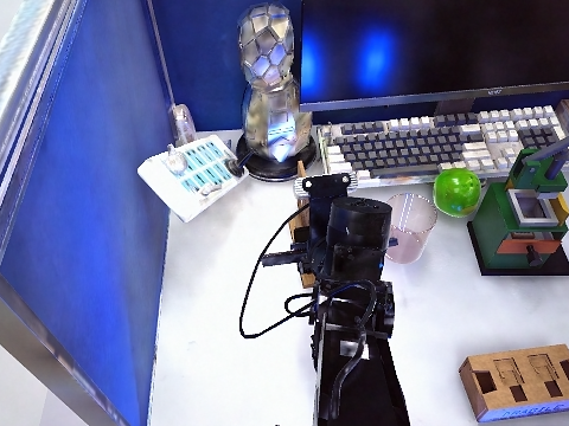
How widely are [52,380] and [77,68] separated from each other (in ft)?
0.952

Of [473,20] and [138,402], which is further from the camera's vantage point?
[473,20]

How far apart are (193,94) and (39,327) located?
640 millimetres

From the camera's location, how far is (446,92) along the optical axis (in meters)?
0.774

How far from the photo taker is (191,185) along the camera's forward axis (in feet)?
2.217

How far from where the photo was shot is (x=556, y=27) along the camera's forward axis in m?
0.708

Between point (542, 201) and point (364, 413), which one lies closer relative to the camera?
point (364, 413)

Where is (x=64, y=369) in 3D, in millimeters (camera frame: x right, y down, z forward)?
(-183, 131, 403)

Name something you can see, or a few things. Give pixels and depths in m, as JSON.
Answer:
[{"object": "green press machine", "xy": [488, 225], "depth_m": 0.760}, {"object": "white rectangular box", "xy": [198, 176], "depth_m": 0.710}, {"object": "parcel", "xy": [534, 392], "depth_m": 0.614}, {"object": "green fruit", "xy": [461, 198], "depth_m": 0.797}]

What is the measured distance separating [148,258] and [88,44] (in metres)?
0.317

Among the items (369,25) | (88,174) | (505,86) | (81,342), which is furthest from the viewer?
(505,86)

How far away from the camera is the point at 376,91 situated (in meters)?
0.758

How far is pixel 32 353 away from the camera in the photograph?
37.4cm

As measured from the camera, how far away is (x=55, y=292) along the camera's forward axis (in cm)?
39.0

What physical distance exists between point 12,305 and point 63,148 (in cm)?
15.7

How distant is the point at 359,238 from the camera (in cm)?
47.3

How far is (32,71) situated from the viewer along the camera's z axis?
0.370 m

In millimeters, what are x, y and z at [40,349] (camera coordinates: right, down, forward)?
(-187, 105, 370)
